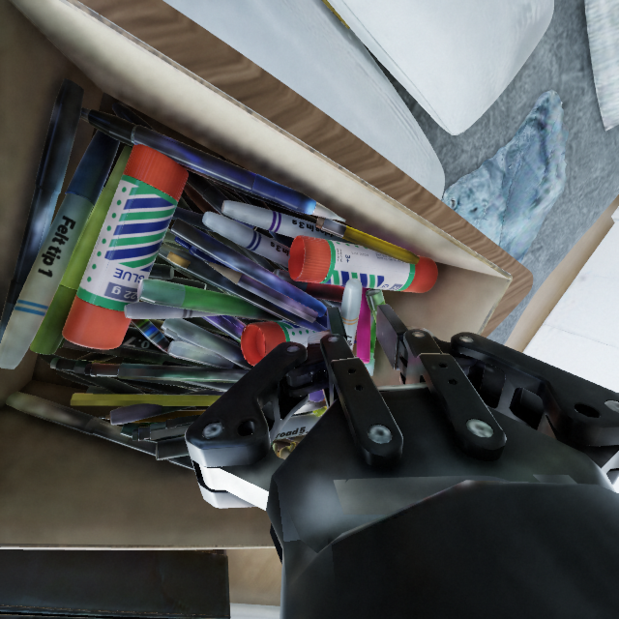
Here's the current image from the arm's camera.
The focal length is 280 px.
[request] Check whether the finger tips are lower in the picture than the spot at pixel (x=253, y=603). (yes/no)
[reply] No
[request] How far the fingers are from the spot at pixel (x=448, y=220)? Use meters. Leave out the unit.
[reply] 0.155
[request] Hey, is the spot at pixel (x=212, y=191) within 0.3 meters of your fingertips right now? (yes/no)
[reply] Yes
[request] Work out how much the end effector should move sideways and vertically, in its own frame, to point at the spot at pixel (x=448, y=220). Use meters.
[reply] 0.099 right and 0.048 up
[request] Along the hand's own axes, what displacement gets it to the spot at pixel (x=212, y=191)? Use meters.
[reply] 0.086 left, 0.073 up and 0.028 forward
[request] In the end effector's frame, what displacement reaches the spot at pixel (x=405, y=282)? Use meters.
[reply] 0.034 right, 0.018 up and 0.020 forward
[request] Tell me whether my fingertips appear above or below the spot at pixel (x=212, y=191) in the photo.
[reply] Below
